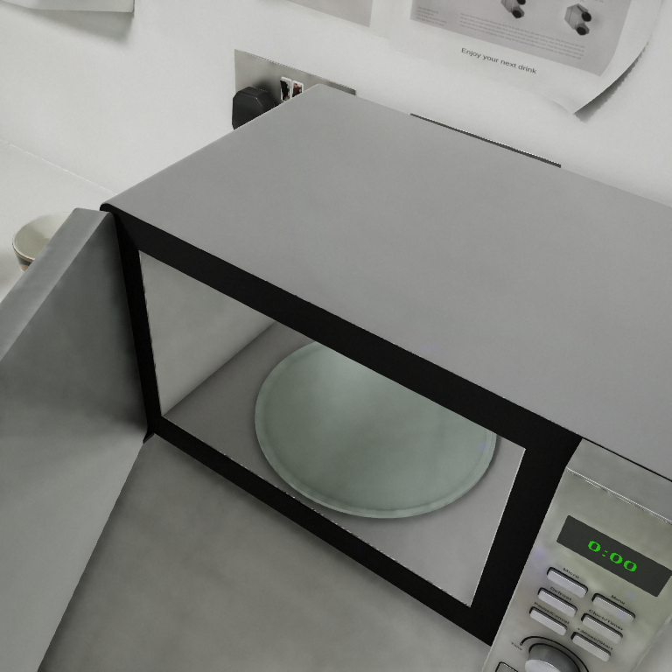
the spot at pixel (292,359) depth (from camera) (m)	0.717
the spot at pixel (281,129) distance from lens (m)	0.630
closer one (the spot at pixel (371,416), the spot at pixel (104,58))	spot at pixel (371,416)
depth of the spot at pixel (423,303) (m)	0.474
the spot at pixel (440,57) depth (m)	0.646
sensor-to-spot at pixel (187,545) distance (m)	0.629
